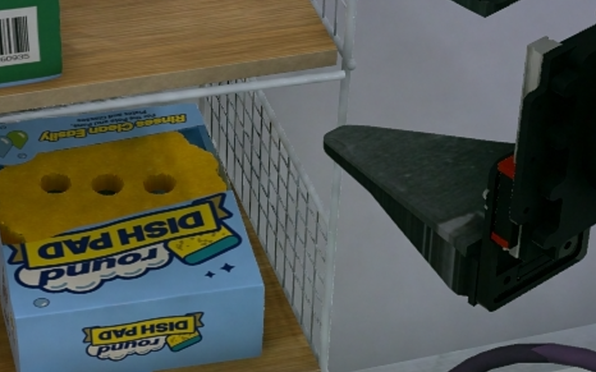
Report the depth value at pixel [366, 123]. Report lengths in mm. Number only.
1179
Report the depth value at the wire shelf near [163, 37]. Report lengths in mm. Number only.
800
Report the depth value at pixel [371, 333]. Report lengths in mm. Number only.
1276
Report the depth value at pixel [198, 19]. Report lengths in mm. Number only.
811
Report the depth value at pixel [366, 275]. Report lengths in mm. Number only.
1247
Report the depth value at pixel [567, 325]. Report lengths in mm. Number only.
1326
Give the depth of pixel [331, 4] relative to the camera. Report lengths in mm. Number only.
1124
